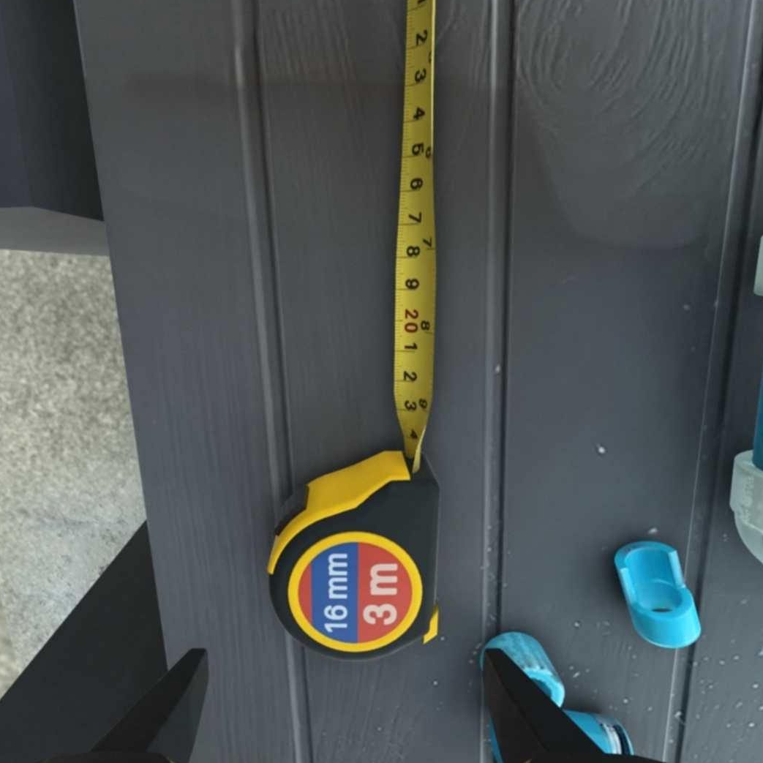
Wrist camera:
In the left-right direction, the spot at [527, 465] is displaced from the claw by 7 cm right.
In the photo, the spot at [249, 151] is found to the left of the gripper.
The approach depth from the fingertips to the spot at [527, 465] is about 6 cm.
The distance separating the tape measure at [358, 559] from the fingertips is 3 cm.
To touch the spot at [179, 262], the robot must shift its gripper 6 cm left, 10 cm up and 6 cm forward.
